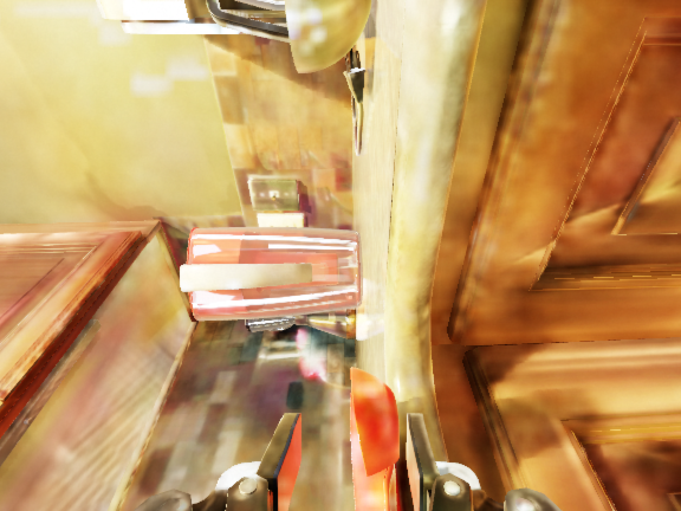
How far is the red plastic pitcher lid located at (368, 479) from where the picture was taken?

about 17.1 cm

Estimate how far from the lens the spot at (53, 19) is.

about 67.9 cm

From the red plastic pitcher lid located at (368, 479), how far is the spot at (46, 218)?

about 109.9 cm

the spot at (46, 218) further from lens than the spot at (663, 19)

yep

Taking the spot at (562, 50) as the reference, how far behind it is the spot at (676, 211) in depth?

about 5.2 cm

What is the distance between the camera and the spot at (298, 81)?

about 72.9 cm

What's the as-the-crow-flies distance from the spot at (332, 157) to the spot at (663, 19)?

about 71.8 cm

